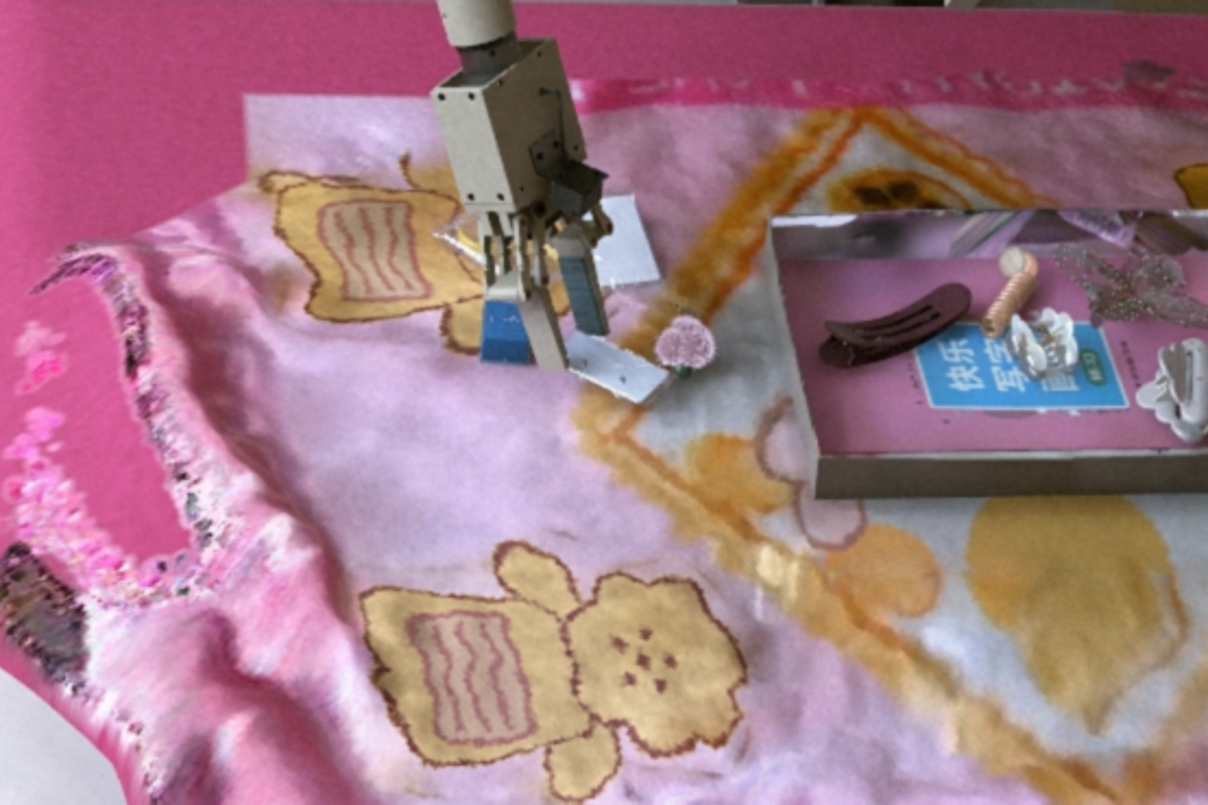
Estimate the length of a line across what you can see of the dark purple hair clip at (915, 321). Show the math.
Actual size ≈ 10.6 cm
Endpoints: (818, 352), (970, 305)
Apparent size = √((970 - 818)² + (352 - 305)²) = 159 px
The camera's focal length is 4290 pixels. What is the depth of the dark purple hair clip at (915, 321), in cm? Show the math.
Depth = focal length · actual size / apparent size = 4290 · 10.6 / 159 = 286.0 cm
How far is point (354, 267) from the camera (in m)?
2.744
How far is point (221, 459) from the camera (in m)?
2.533
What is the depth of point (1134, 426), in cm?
266.7
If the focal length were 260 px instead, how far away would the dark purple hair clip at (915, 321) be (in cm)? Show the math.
Depth = focal length · actual size / apparent size = 260 · 10.6 / 159 = 17.3 cm
